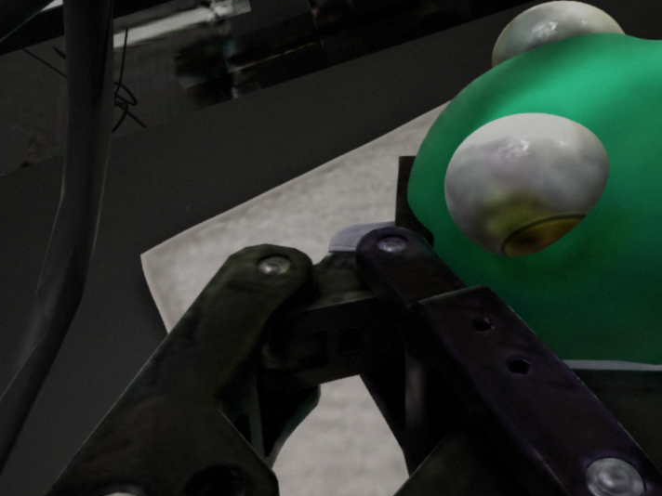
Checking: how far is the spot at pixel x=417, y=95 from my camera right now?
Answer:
32.8 cm
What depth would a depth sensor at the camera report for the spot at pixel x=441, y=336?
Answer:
9.4 cm
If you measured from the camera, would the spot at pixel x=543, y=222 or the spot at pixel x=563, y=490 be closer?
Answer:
the spot at pixel x=563, y=490
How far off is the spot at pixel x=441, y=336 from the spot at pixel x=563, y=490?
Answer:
2.7 cm
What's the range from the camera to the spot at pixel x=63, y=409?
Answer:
28.1 cm
